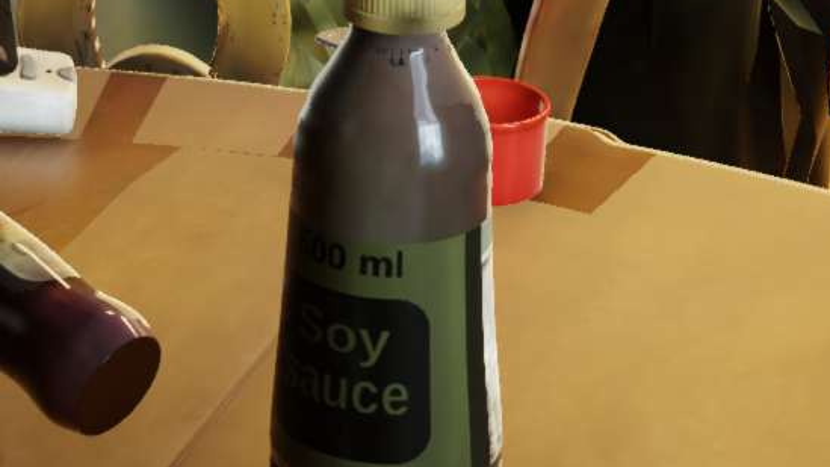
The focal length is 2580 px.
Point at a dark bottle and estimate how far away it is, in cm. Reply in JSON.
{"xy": [363, 464], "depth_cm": 72.2}
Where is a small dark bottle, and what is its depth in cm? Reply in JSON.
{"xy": [47, 324], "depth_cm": 79.7}
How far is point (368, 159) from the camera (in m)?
0.68
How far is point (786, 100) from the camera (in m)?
2.02
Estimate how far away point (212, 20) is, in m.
2.79
